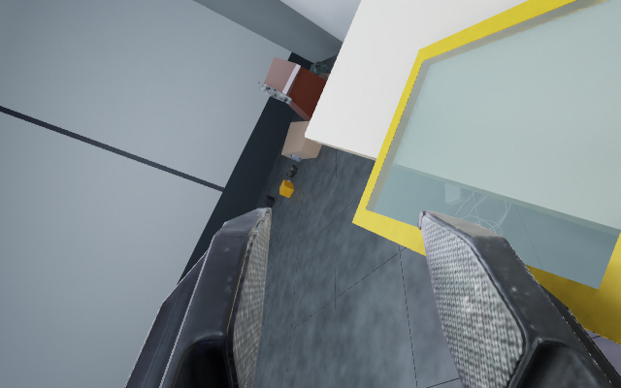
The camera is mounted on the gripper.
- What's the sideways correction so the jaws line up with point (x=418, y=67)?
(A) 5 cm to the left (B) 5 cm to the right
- (B)
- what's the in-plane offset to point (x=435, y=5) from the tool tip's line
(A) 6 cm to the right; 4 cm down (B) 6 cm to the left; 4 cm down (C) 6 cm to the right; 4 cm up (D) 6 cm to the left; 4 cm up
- (C)
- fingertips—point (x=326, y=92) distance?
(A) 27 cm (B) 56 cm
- (A)
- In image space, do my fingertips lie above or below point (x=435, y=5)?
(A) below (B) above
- (A)
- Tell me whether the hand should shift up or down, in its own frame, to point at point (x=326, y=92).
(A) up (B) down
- (B)
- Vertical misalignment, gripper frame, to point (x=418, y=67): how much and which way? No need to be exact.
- 2 cm up.
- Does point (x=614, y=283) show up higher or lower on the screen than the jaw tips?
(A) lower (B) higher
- (A)
